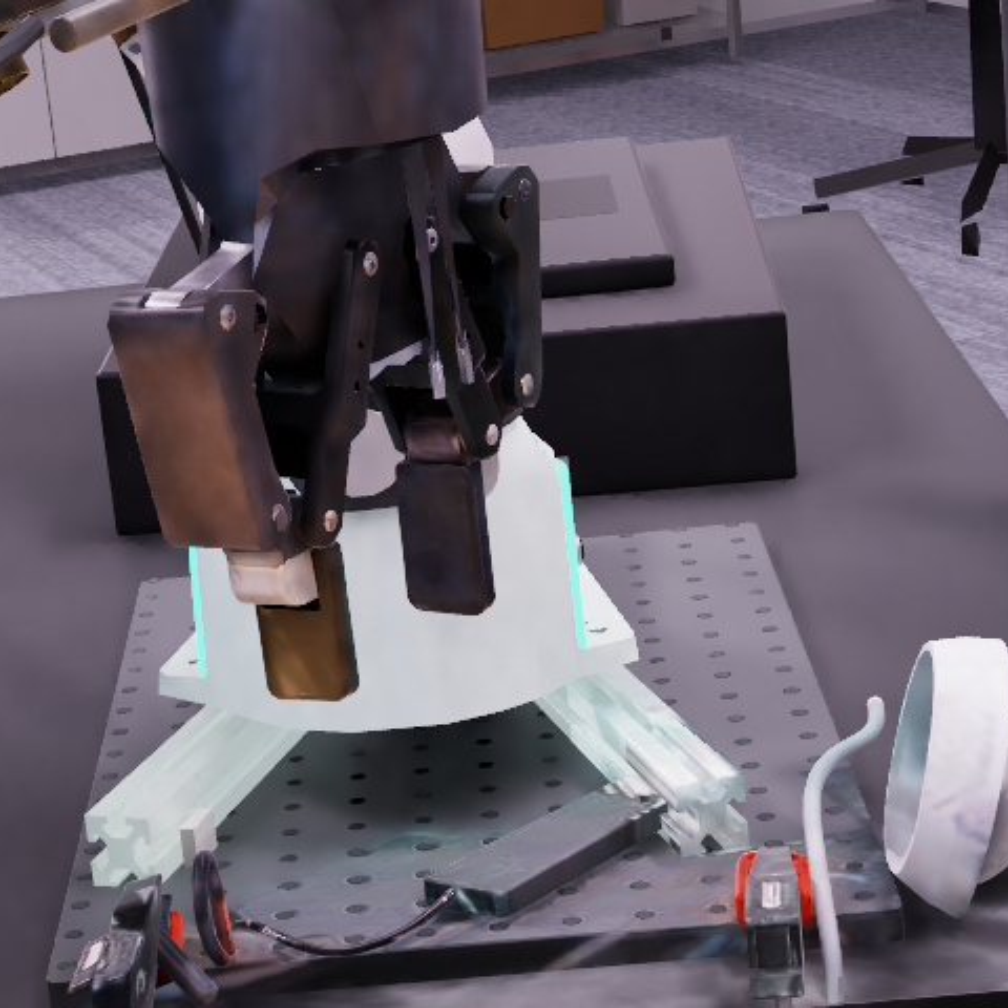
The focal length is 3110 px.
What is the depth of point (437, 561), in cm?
74.9
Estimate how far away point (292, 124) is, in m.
0.659
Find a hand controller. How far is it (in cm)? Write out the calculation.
Pixel: (958, 824)
Edge pixels: (992, 638), (992, 877)
Span in the image = 877 - 638 = 239 px
Physical span ≈ 8.6 cm
Distance = focal length * physical span / span in the image = 3110 * 8.6 / 239 = 111.9 cm
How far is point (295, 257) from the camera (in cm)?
67.3
